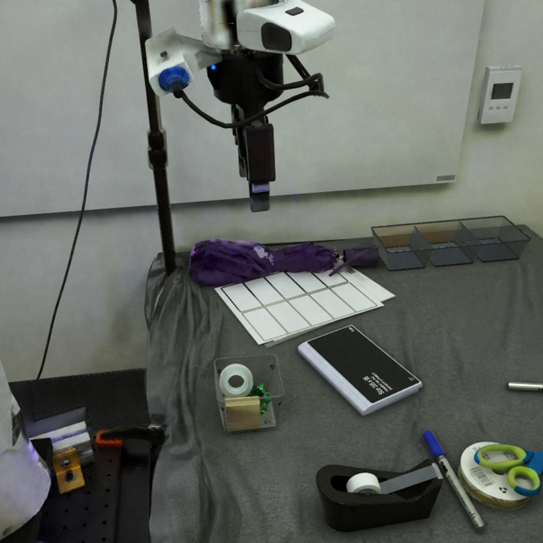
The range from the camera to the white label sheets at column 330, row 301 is 1.21 metres.
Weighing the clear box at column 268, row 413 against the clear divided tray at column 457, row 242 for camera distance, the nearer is the clear box.
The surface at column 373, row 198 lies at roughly 1.41 metres from the camera.
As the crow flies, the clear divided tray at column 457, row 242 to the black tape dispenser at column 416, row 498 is 0.80 metres.
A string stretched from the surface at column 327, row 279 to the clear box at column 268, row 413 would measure 0.46 metres.
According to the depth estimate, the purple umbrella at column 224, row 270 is 1.25 metres from the camera.
